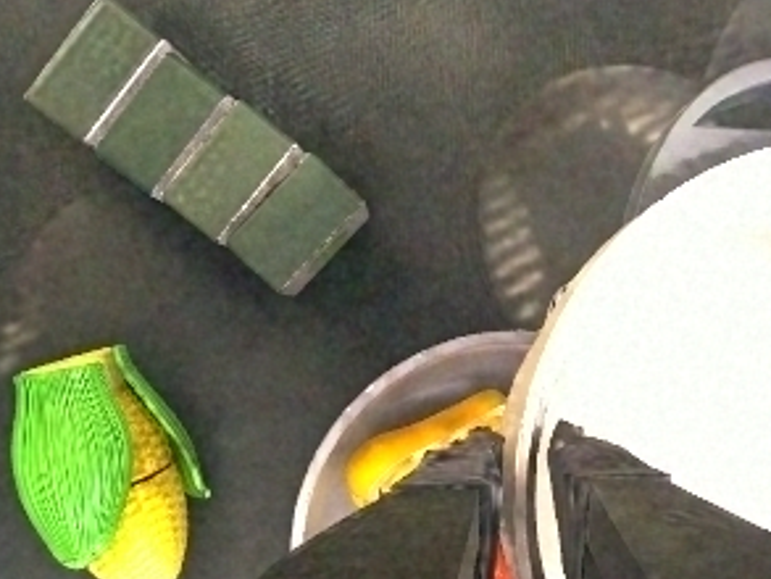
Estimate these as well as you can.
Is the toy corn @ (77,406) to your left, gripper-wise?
Yes
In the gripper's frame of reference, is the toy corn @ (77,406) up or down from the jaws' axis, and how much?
Down 4.8 cm
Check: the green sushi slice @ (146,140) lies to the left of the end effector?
Yes
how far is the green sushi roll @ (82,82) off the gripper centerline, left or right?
Left 12.0 cm
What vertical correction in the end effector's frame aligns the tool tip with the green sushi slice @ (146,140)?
Up 1.6 cm
